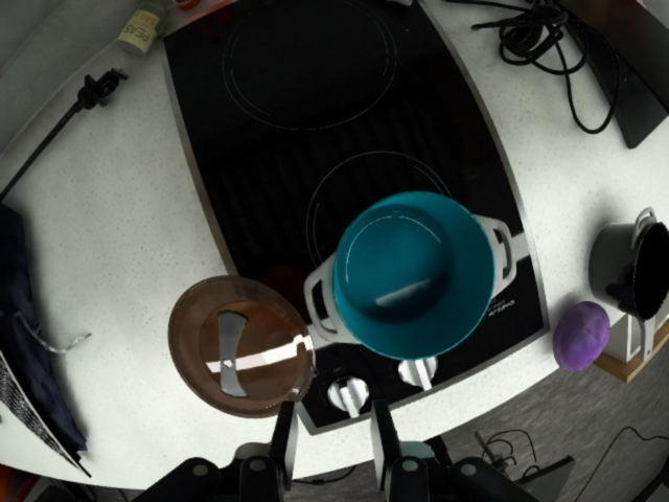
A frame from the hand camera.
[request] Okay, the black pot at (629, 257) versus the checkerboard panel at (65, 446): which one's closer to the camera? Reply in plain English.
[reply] the black pot
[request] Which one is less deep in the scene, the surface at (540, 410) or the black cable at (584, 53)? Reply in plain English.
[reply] Going with the black cable at (584, 53).
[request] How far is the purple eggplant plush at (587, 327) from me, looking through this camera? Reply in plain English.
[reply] I'd estimate 0.226 meters.
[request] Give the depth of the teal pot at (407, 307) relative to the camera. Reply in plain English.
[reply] Somewhere near 0.267 meters.
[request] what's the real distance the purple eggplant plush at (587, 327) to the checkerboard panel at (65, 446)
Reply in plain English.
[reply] I get 0.720 meters.
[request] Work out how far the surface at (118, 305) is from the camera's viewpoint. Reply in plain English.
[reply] I'd say 0.272 meters.
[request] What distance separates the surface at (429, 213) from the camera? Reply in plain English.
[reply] It's 0.247 meters away.
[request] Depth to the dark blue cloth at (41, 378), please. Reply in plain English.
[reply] Estimated at 0.230 meters.
